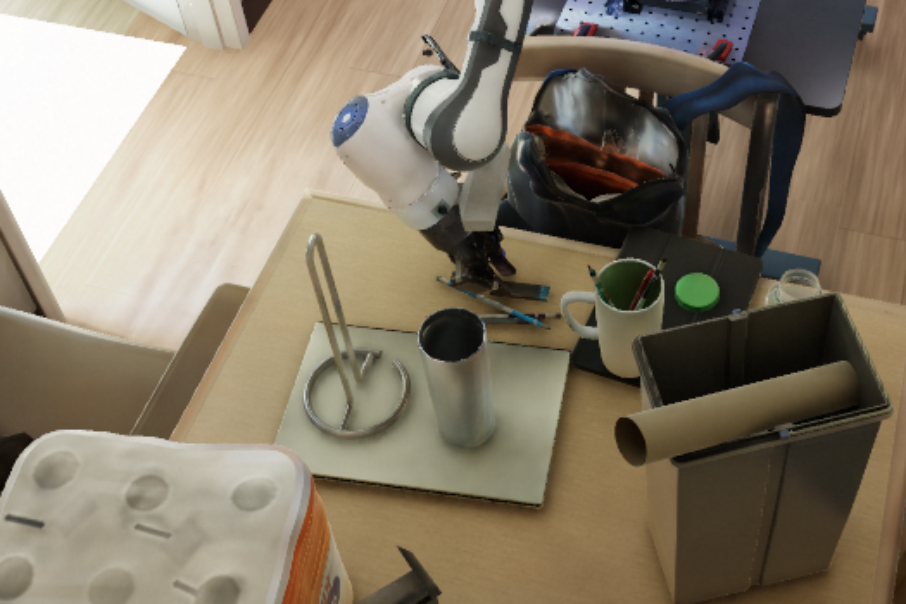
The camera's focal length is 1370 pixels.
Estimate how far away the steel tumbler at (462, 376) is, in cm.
160.5
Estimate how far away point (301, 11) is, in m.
3.490
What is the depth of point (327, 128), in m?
3.201
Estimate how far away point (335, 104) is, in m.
3.254
